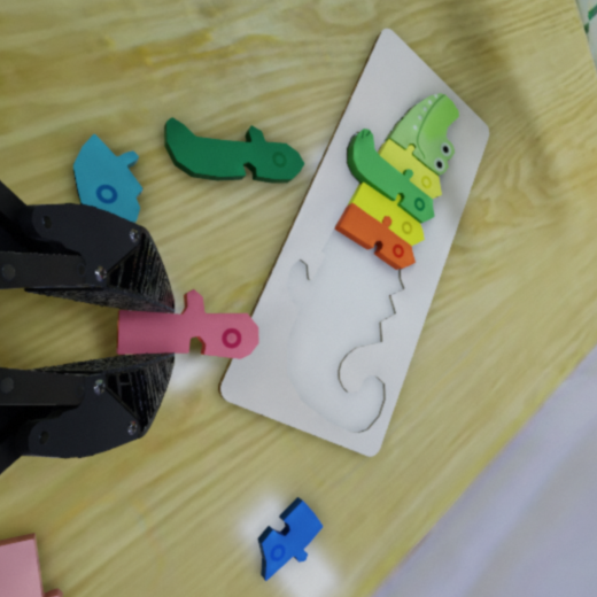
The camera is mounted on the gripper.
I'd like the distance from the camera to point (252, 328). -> 21.6 cm
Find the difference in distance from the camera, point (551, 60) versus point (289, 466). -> 16.6 cm
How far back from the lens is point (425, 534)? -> 31.4 cm
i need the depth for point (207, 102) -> 26.7 cm
